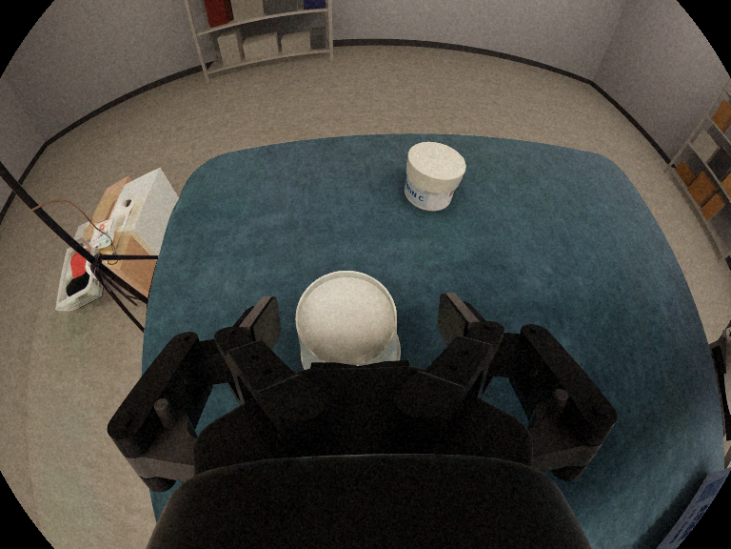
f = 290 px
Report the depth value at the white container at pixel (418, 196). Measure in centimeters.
The white container at pixel (418, 196) sits about 25.8 centimeters away.
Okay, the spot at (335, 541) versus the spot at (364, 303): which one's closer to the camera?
That's the spot at (335, 541).
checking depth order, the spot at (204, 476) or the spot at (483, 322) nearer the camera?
the spot at (204, 476)
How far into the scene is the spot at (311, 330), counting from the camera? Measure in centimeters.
Close to 15.0 centimeters.
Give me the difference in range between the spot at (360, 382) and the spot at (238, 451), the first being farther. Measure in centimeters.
It's 2.6 centimeters farther away.
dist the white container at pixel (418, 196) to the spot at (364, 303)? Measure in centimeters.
Estimated: 14.2 centimeters.
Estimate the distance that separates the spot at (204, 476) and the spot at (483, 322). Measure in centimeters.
I get 10.5 centimeters.
